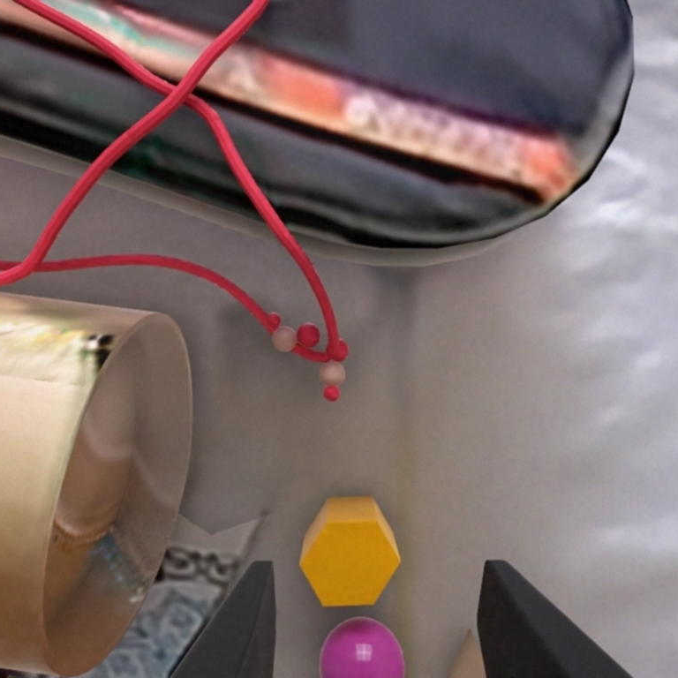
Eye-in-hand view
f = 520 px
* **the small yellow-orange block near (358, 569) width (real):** 0.02 meters
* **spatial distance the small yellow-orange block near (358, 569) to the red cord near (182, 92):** 0.10 meters
